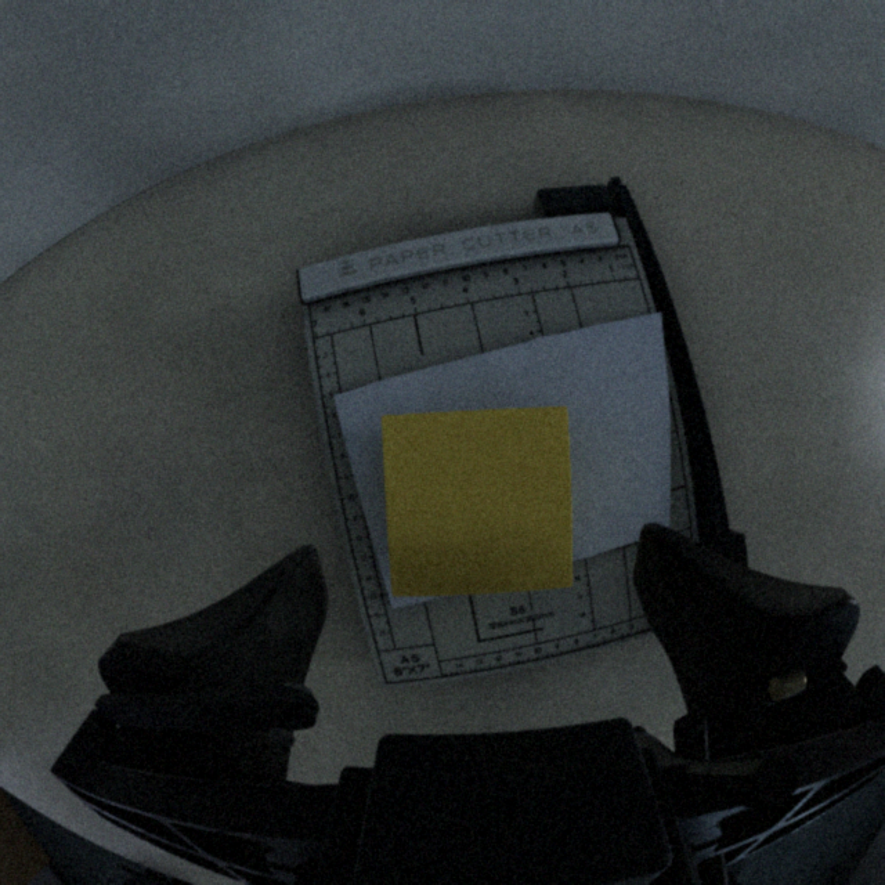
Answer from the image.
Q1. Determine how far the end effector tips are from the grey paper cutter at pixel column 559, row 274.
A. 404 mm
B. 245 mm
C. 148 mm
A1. C. 148 mm

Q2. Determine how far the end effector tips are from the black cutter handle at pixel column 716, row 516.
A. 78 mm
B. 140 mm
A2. B. 140 mm

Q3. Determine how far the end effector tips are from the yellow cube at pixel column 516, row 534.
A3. 19 mm

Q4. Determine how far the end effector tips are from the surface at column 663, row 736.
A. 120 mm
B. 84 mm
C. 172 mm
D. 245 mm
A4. D. 245 mm

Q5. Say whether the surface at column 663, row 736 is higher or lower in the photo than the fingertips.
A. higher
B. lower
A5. B. lower

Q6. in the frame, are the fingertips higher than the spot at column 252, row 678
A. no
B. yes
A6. B. yes

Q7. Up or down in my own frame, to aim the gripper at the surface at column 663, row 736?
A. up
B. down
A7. B. down

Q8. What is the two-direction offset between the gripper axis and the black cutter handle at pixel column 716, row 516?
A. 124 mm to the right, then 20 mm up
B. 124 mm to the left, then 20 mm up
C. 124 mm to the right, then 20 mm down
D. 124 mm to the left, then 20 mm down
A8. C. 124 mm to the right, then 20 mm down

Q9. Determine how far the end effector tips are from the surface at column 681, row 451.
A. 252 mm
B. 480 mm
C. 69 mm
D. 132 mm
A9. D. 132 mm

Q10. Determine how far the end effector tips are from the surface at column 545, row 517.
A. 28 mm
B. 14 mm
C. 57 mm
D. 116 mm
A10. A. 28 mm

